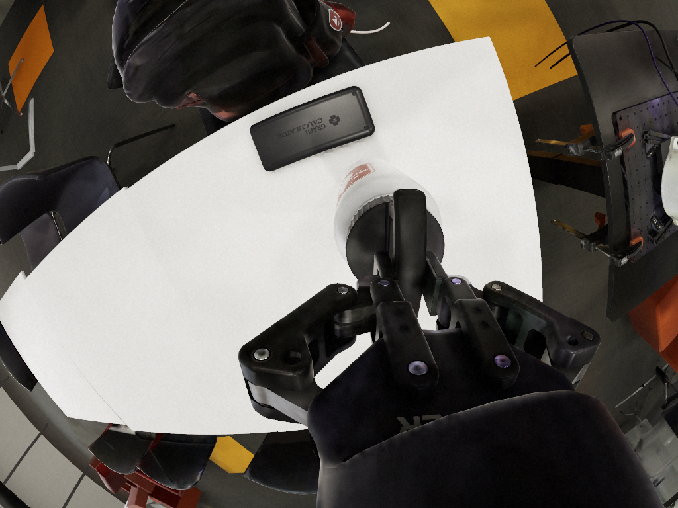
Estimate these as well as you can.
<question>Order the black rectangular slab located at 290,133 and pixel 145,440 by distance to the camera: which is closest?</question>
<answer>The black rectangular slab located at 290,133.</answer>
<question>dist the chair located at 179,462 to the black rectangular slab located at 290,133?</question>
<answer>About 159.2 centimetres.</answer>
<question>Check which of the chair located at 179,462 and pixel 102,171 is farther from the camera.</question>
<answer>The chair located at 179,462.</answer>
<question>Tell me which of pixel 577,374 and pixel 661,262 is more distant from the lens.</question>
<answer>Pixel 661,262.</answer>
